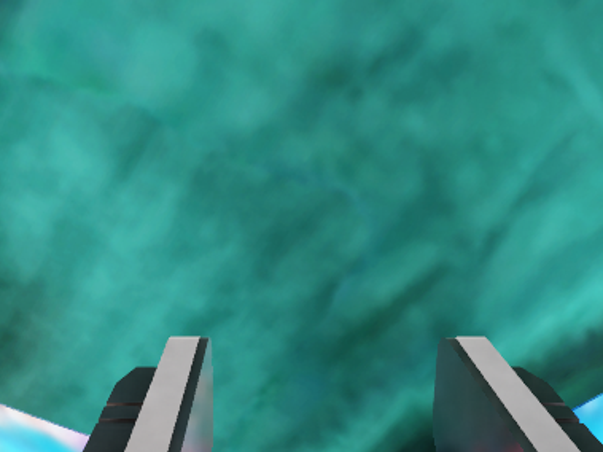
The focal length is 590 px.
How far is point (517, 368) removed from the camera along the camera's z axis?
99mm

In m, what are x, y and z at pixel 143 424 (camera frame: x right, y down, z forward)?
(-0.020, 0.025, 0.075)

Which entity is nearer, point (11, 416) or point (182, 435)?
point (182, 435)

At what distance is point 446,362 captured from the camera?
100 millimetres

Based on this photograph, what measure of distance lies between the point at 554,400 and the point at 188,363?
0.054 meters

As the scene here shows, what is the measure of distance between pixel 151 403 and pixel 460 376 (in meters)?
0.047

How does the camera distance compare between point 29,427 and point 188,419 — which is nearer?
point 188,419

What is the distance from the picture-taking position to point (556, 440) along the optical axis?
2.94 inches

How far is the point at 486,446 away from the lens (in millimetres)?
84

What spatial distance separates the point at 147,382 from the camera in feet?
0.300

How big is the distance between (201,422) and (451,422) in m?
0.040

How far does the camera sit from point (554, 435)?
76mm

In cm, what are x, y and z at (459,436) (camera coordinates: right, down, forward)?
(2.4, 3.3, 9.5)

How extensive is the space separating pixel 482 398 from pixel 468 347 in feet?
0.043

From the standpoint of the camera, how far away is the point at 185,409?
78mm

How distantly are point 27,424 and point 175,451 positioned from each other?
0.141 feet

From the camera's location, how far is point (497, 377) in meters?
0.088

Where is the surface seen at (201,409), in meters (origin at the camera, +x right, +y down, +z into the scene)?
(-0.015, 0.027, 0.089)

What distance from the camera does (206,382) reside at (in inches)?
3.72

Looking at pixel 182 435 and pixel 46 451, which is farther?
pixel 46 451
